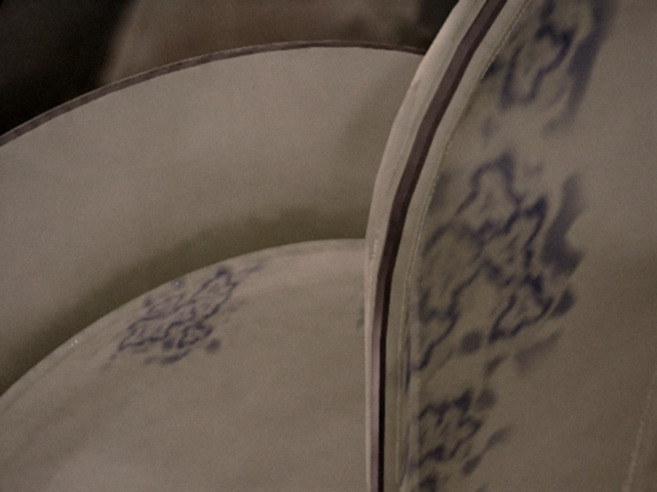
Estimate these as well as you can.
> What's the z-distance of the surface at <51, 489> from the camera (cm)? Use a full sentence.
Measured from the camera, the surface at <51, 489> is 18.4 cm away.
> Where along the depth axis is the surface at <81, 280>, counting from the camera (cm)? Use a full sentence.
Along the camera's viewing axis, the surface at <81, 280> is 16.1 cm out.
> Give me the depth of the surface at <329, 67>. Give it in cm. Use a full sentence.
Seen from the camera, the surface at <329, 67> lies at a depth of 15.9 cm.
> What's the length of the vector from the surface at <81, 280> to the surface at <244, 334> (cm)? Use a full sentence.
The straight-line distance between the surface at <81, 280> and the surface at <244, 334> is 4.6 cm.
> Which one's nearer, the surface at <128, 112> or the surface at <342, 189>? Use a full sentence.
Weighing the surface at <128, 112> against the surface at <342, 189> for camera distance, the nearer is the surface at <128, 112>.
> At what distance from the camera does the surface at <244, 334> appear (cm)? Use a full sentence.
The surface at <244, 334> sits 19.1 cm from the camera.
